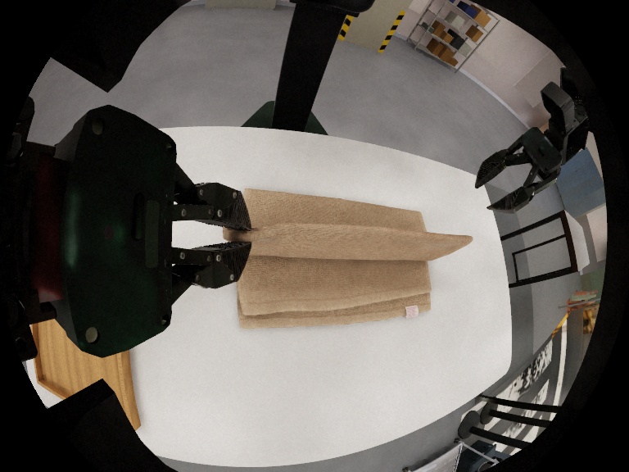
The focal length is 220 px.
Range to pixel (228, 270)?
15.0 cm

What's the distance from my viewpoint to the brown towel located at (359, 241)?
25.5 cm

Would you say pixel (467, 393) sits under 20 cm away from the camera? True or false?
False

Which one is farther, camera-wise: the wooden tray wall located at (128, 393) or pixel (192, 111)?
Pixel (192, 111)

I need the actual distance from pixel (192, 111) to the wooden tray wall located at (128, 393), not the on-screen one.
166.9 cm

